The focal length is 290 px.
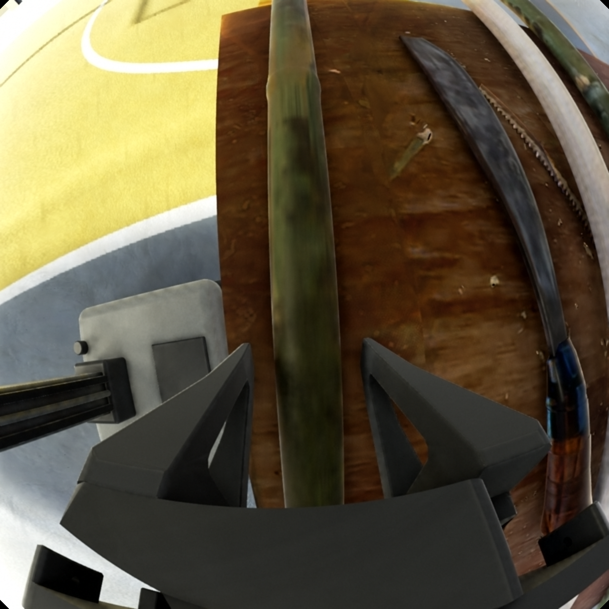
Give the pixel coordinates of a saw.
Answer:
(521, 130)

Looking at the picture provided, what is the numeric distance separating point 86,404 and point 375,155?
67.7cm

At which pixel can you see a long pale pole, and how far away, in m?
(552, 94), 0.103 m

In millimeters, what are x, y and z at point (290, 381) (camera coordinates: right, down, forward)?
(-5, 28, 103)

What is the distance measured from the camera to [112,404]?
55.2cm

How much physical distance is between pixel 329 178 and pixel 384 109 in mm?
58

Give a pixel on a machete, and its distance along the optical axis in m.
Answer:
(561, 379), 0.101 m

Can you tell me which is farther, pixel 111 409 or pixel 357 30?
pixel 111 409

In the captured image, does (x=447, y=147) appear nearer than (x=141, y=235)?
Yes

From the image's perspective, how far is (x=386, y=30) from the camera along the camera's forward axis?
0.141 metres

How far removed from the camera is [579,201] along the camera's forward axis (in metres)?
0.119

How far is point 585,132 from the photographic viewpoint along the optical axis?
94mm

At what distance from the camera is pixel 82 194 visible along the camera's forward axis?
0.921 m

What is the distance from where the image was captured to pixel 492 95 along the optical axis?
0.130 metres

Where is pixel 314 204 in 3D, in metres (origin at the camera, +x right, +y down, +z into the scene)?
(0.004, -0.038, 0.107)

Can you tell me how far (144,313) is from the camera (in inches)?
25.63

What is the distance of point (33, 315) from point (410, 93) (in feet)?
4.876

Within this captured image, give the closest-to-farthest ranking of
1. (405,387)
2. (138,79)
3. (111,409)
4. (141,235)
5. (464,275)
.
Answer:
(405,387) < (464,275) < (111,409) < (141,235) < (138,79)

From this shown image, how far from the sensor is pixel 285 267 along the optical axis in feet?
0.347

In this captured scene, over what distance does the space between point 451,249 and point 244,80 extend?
15.8cm
